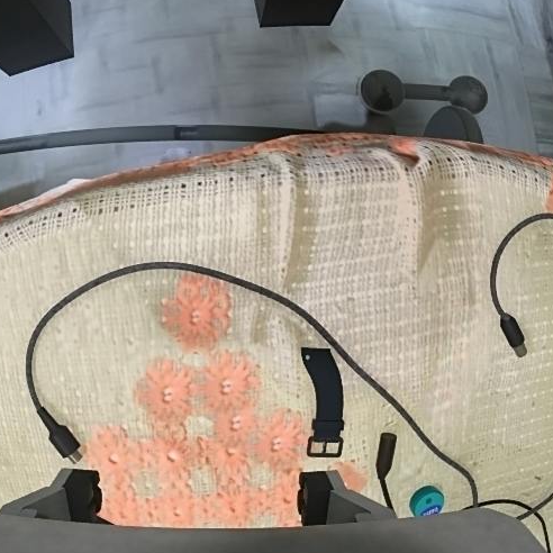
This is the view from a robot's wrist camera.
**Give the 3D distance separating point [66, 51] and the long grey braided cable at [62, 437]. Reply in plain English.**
Around 726 millimetres.

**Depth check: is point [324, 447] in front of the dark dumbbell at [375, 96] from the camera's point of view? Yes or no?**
Yes

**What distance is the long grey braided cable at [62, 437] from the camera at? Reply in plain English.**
Close to 273 millimetres.

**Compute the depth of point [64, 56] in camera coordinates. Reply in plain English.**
The camera is 699 millimetres from point [64, 56].

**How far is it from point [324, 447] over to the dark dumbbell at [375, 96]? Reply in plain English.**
About 641 millimetres apart.

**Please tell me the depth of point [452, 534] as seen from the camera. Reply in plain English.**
Close to 96 millimetres.

